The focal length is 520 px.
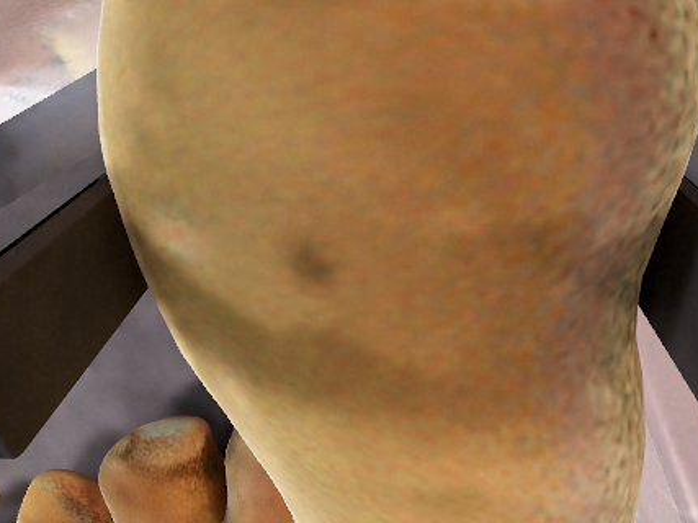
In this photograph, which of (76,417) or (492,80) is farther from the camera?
(76,417)

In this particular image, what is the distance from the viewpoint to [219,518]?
220 millimetres

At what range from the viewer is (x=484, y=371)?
1.95 inches

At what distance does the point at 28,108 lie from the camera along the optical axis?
225mm

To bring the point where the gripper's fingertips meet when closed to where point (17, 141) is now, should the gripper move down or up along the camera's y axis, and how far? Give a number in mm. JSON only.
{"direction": "up", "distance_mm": 41}

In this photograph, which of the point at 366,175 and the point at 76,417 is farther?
the point at 76,417

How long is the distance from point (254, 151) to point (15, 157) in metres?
0.234

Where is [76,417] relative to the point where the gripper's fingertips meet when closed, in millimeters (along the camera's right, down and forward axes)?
(-137, 84, 181)

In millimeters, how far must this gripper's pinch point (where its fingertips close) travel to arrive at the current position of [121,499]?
201

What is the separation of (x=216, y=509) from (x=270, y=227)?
0.690ft

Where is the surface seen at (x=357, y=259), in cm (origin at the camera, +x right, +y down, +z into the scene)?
(0.1, 0.0, 4.5)

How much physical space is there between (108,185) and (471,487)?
0.169 ft

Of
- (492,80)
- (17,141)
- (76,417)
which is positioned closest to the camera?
(492,80)

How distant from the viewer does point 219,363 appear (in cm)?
5.7

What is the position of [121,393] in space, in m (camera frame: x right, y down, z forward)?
(-0.106, 0.061, 0.249)

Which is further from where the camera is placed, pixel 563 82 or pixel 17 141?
pixel 17 141

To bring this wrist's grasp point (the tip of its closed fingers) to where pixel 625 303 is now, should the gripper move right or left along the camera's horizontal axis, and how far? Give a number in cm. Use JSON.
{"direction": "right", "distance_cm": 2.3}

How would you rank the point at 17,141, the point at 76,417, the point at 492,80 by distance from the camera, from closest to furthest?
1. the point at 492,80
2. the point at 17,141
3. the point at 76,417

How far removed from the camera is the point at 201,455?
222 mm

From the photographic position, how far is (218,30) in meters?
0.043

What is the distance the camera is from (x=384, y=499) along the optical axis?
0.180 ft

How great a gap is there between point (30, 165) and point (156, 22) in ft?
0.727

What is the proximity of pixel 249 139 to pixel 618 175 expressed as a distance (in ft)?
0.105

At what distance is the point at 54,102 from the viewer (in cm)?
22.3

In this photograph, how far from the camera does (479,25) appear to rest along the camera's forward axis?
1.54 inches

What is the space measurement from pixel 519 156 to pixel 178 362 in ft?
0.739

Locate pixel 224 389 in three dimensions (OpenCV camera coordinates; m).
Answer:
(-0.014, 0.014, 0.059)
